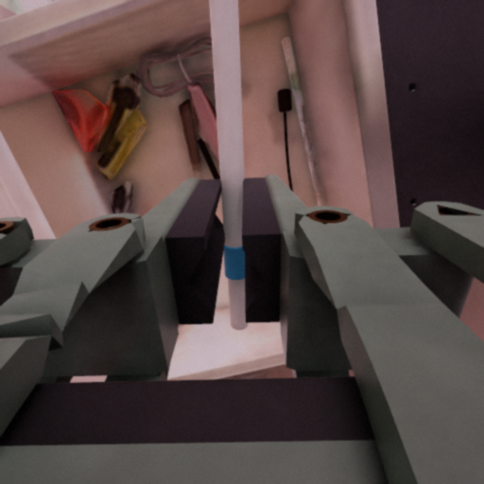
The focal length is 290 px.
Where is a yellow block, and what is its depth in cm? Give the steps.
Location: (123, 136)
Edge pixels: (102, 173), (143, 115)
Apparent size = √((143 - 102)² + (173 - 115)²) = 71 px
Actual size ≈ 6.5 cm
Depth = focal length × actual size / apparent size = 290 × 6.5 / 71 = 26.5 cm
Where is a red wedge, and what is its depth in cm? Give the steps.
Location: (90, 116)
Edge pixels: (68, 123), (103, 104)
Apparent size = √((103 - 68)² + (123 - 104)²) = 40 px
Actual size ≈ 3.6 cm
Depth = focal length × actual size / apparent size = 290 × 3.6 / 40 = 26.1 cm
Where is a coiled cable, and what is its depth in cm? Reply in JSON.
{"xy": [164, 57], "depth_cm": 23.3}
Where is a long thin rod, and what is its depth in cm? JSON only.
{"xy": [310, 149], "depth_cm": 26.2}
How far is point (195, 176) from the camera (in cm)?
27.4
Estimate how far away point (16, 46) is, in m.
0.168
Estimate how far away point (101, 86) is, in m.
0.252
